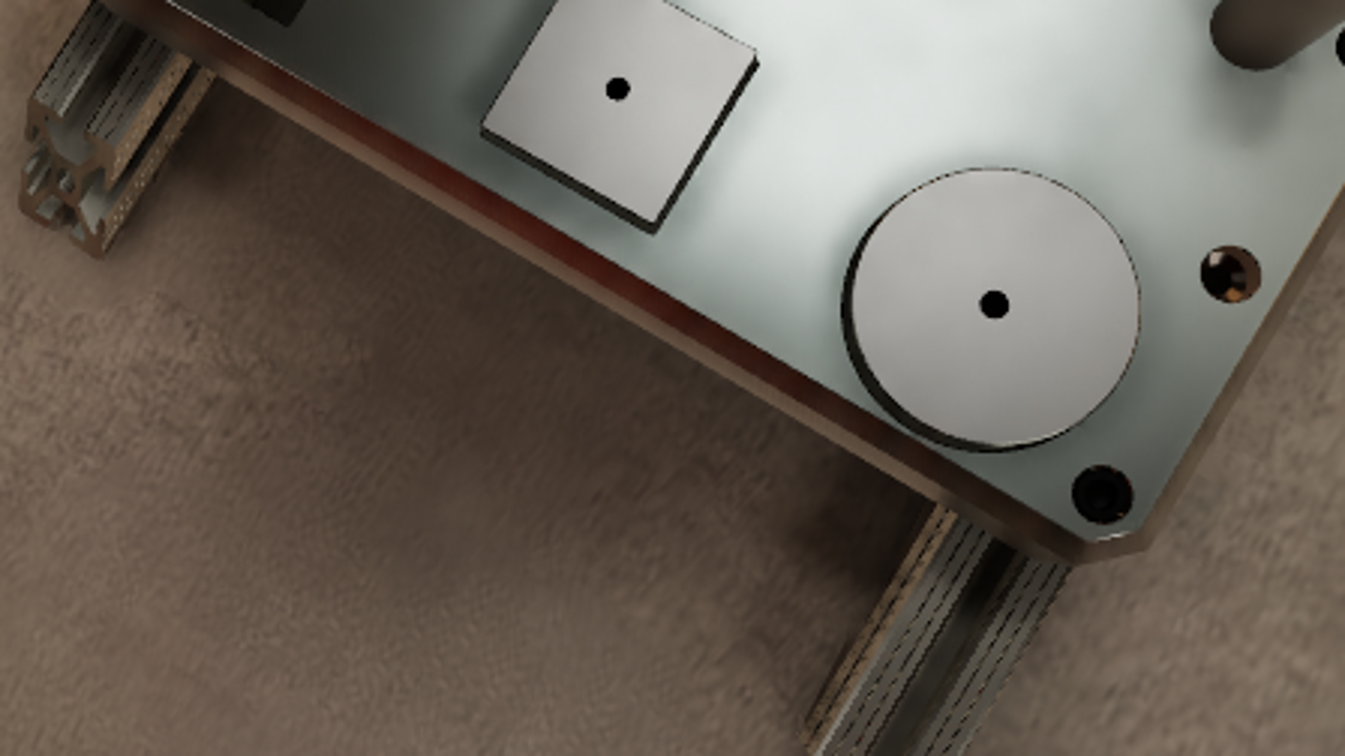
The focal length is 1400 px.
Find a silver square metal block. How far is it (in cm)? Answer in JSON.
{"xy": [640, 136], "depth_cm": 25.7}
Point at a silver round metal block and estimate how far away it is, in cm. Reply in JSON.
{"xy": [947, 328], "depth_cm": 24.9}
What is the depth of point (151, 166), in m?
0.34
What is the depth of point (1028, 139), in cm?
25.7
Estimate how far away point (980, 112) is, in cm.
25.8
